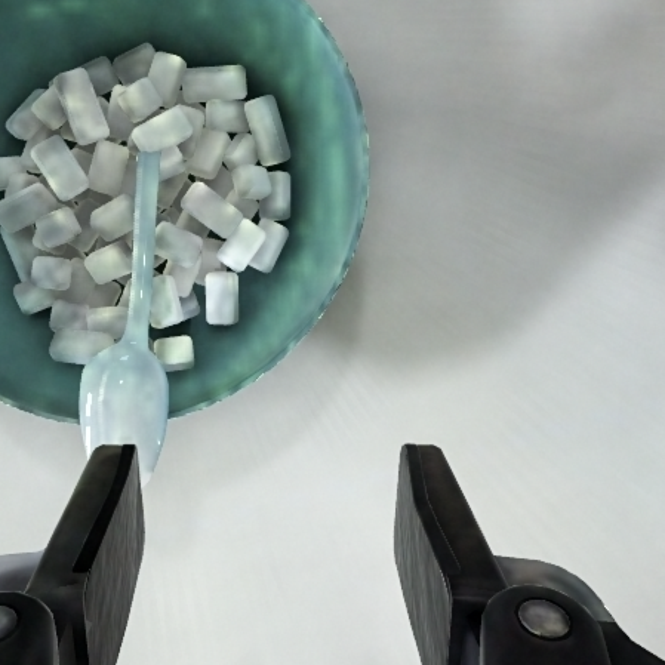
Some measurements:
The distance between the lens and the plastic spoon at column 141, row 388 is 234 mm.
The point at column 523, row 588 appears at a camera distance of 82 mm.
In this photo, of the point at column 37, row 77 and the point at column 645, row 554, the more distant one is the point at column 645, row 554.
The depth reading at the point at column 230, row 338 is 287 mm.
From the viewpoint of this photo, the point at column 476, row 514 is 328 mm away.
